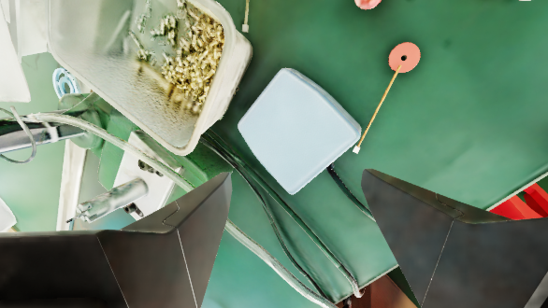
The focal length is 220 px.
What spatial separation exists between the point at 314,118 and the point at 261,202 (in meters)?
0.109

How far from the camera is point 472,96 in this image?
0.152 m

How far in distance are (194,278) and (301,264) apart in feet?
0.701

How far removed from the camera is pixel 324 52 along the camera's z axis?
18.0 centimetres

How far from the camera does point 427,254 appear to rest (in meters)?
0.070

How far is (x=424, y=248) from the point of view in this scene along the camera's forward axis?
2.81 inches

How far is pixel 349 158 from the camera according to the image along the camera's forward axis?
0.198m

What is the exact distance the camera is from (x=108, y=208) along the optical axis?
0.198m

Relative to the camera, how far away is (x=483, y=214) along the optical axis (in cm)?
6.2

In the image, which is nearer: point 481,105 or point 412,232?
point 412,232

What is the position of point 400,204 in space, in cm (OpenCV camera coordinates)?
(4.7, 1.9, 8.1)

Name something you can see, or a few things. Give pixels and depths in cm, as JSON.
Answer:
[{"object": "light blue box", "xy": [276, 127], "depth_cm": 18.6}, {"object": "hose", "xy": [24, 119], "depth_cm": 20.0}]

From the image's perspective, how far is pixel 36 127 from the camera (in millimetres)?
208

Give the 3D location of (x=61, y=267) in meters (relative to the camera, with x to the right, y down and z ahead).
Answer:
(-0.037, 0.020, 0.040)

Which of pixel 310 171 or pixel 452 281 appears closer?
pixel 452 281

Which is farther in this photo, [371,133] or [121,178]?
[121,178]

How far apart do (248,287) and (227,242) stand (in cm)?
7.2

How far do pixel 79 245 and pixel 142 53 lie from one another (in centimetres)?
26.5
